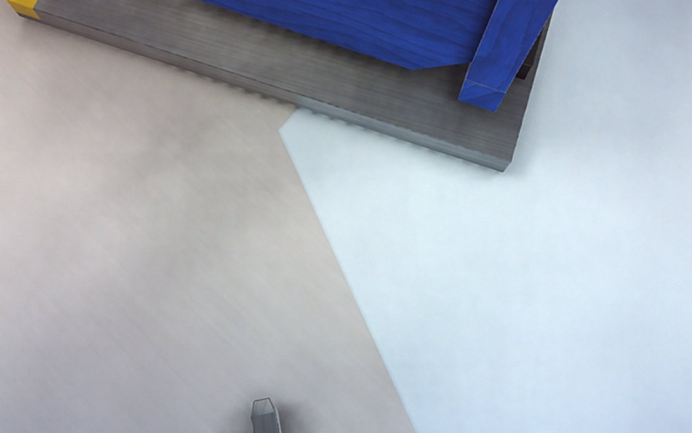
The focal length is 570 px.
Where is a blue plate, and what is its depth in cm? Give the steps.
Location: (486, 96)
Opposite edges: (463, 81), (504, 94)
Apparent span = sqrt((504 - 463)^2 + (94 - 81)^2) = 43 px
True span ≈ 1.2 cm
Distance from the camera = focal length * true span / apparent span = 570 * 1.2 / 43 = 15.9 cm
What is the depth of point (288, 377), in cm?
16.8
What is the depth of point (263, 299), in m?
0.17
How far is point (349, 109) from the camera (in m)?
0.18
